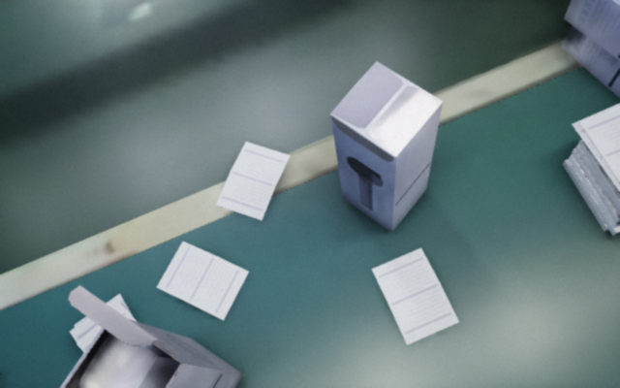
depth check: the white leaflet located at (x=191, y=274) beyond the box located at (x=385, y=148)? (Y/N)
Y

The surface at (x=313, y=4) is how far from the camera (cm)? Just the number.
76.0

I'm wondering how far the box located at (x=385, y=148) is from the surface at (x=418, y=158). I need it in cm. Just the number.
6.9

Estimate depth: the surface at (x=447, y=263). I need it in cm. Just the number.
60.9

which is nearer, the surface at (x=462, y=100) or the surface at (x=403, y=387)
surface at (x=403, y=387)

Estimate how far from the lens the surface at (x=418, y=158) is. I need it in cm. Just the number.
52.2

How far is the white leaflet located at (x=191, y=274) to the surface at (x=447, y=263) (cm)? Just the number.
27.1

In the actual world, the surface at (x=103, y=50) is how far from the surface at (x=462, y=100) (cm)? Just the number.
46.3

